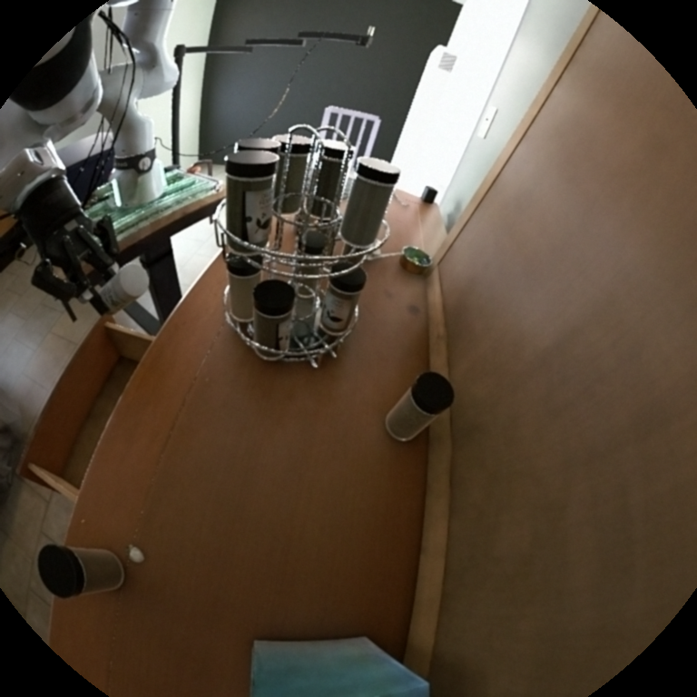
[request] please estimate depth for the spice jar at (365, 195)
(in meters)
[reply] 0.250
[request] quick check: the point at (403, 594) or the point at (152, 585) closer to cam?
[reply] point at (152, 585)
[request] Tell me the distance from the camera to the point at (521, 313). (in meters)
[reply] 0.253
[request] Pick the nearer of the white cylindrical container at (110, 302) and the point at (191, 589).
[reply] point at (191, 589)
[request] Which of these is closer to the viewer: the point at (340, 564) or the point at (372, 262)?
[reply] point at (340, 564)
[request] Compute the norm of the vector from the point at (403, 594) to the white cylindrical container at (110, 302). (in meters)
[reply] 0.446
